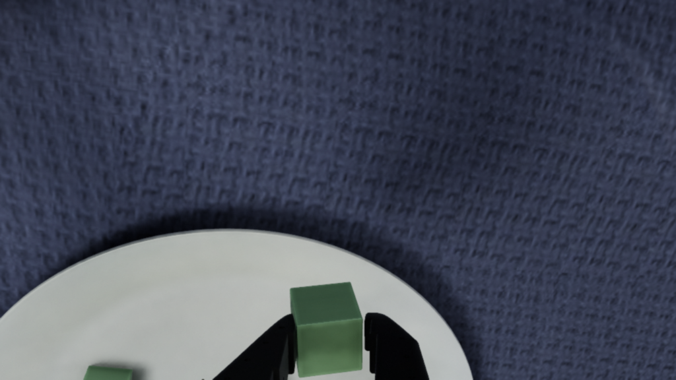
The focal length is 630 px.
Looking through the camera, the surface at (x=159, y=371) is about 30 centimetres away.
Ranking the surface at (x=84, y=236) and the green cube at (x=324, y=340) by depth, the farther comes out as the surface at (x=84, y=236).
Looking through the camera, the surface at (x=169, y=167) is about 26 centimetres away.
